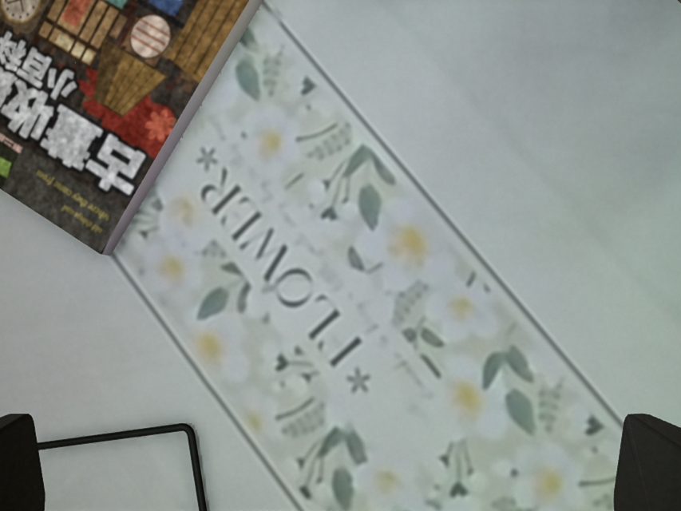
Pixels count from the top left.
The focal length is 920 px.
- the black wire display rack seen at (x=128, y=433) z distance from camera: 52 cm
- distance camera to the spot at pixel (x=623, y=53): 44 cm
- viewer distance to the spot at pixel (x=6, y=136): 53 cm
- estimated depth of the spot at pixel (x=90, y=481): 53 cm
